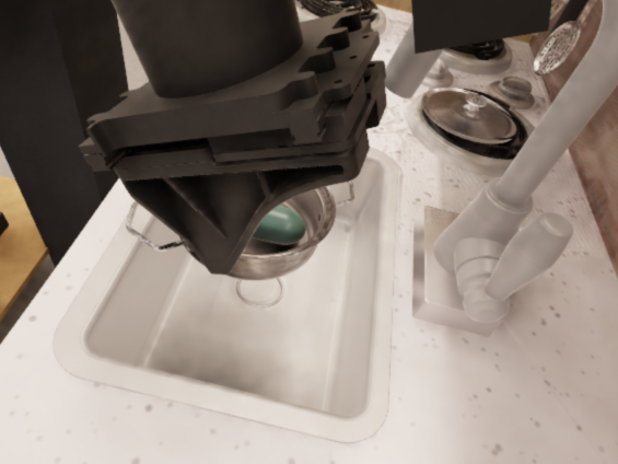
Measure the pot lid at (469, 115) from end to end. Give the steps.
Actual size ≈ 9.4 cm
Edge pixels: (421, 99), (516, 131)
Size in the image = √((516 - 421)² + (131 - 99)²) = 100 px
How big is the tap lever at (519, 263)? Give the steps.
Actual size ≈ 5.4 cm
Edge pixels: (488, 295), (566, 217)
Size in the image = √((566 - 488)² + (295 - 217)²) = 110 px
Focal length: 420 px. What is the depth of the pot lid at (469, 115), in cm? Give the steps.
Distance = focal length · actual size / size in the image = 420 · 9.4 / 100 = 39.5 cm
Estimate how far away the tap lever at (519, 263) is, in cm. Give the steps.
Distance = focal length · actual size / size in the image = 420 · 5.4 / 110 = 20.6 cm
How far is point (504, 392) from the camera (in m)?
0.25
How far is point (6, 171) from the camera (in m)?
1.13
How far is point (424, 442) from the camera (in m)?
0.22
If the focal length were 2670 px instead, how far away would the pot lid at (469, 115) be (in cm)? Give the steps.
Distance = focal length · actual size / size in the image = 2670 · 9.4 / 100 = 251.0 cm
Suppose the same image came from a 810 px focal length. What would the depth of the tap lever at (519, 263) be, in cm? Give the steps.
Distance = focal length · actual size / size in the image = 810 · 5.4 / 110 = 39.8 cm
